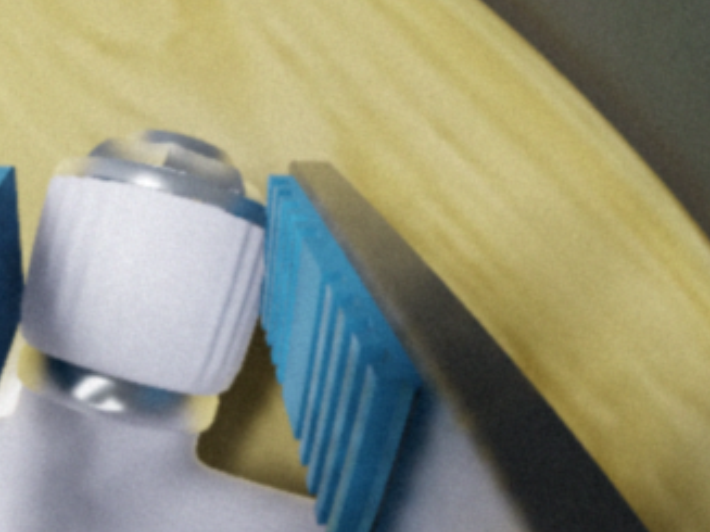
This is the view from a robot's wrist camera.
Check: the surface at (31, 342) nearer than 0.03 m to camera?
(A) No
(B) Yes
(A)
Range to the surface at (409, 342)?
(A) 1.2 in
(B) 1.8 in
(B)
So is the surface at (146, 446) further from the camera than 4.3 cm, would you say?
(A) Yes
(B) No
(A)
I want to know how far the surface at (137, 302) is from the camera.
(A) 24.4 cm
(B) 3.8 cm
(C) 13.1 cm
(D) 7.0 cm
(D)
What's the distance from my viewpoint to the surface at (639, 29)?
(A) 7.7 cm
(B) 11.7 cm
(B)
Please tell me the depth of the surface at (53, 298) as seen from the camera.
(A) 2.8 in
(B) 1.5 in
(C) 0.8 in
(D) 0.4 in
(A)
